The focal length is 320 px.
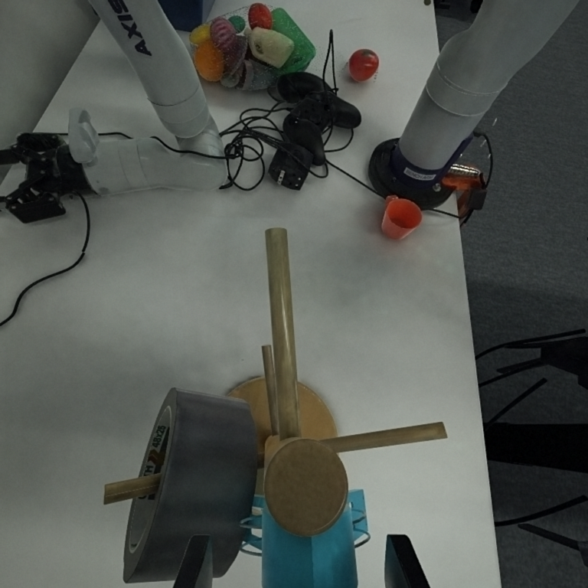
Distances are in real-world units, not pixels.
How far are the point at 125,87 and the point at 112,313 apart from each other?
0.47 m

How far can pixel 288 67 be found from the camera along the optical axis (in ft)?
2.04

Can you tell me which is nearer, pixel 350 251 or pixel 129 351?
pixel 129 351

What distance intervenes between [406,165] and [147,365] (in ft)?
1.64

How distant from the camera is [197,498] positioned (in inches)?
6.40

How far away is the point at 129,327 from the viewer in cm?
44.7

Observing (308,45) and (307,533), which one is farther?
(308,45)

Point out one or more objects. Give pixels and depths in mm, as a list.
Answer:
- wooden mug stand (295, 491): 85 mm
- plug adapter (279, 167): 523 mm
- red cup (405, 221): 549 mm

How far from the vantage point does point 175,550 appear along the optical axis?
0.16 metres

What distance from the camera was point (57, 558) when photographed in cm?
34.4

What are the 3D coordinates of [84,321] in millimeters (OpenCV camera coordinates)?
(-288, 37, 445)

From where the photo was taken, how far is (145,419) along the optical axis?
403 millimetres

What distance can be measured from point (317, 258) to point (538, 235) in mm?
1498

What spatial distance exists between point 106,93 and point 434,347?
743mm

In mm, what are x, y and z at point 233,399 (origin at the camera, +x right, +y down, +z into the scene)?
(-42, 73, 224)

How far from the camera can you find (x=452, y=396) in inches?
17.55

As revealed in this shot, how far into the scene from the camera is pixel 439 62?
0.41 meters

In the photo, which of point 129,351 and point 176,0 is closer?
point 129,351
